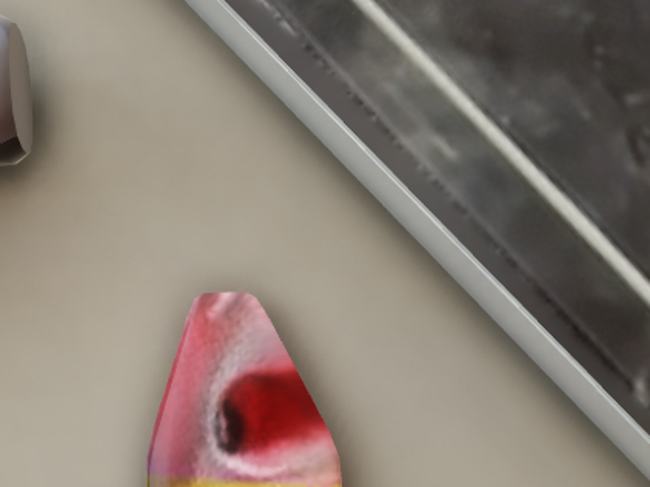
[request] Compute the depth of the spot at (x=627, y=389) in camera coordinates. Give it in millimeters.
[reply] Looks like 172 millimeters.
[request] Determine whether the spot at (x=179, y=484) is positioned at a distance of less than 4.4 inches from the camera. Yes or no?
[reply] No
